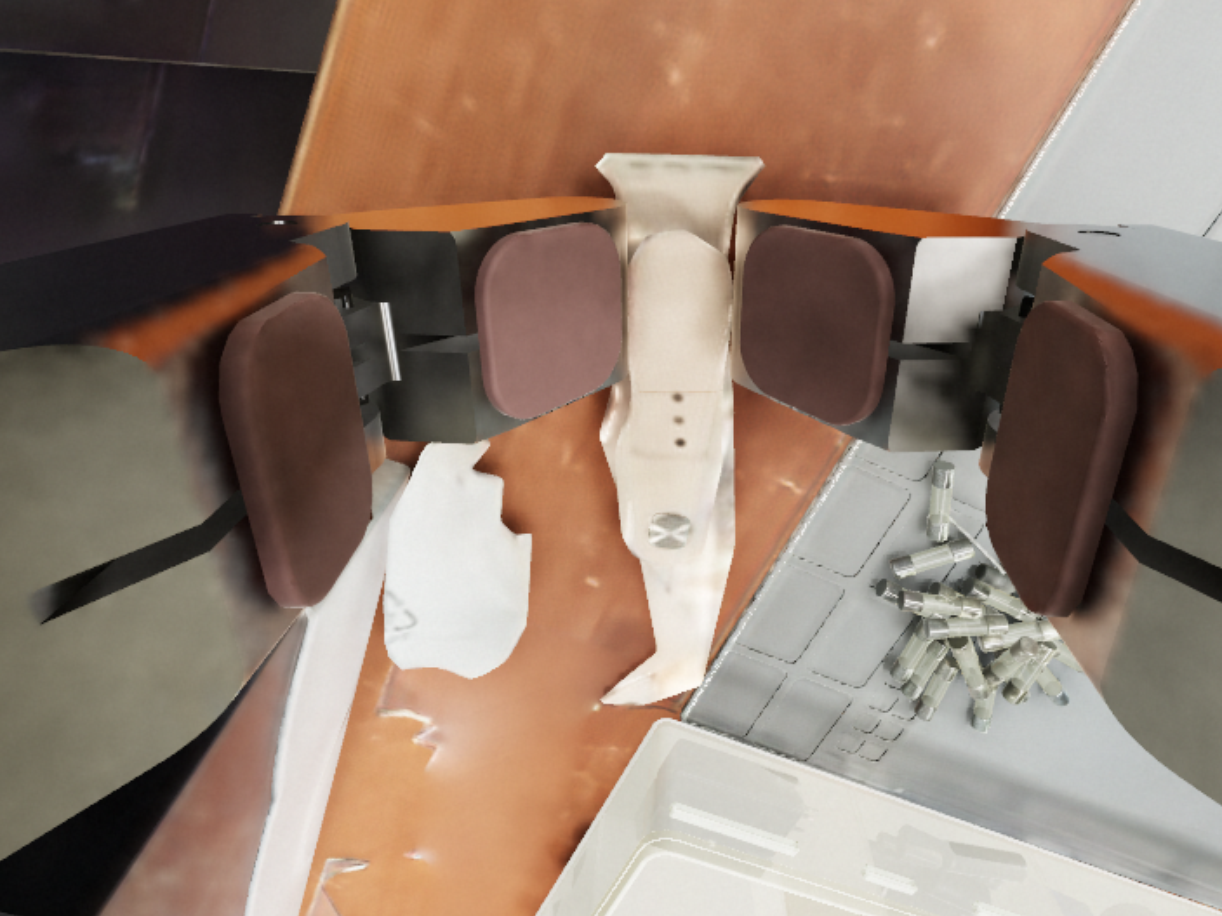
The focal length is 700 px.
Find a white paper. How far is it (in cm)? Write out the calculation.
Location: (461, 562)
Edges: (387, 553), (530, 561)
Apparent span = √((530 - 387)² + (561 - 553)²) = 143 px
Real span ≈ 3.4 cm
Depth = focal length × real span / apparent span = 700 × 3.4 / 143 = 16.6 cm
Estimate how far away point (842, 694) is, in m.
0.201
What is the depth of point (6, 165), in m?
0.266
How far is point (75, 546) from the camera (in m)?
0.050
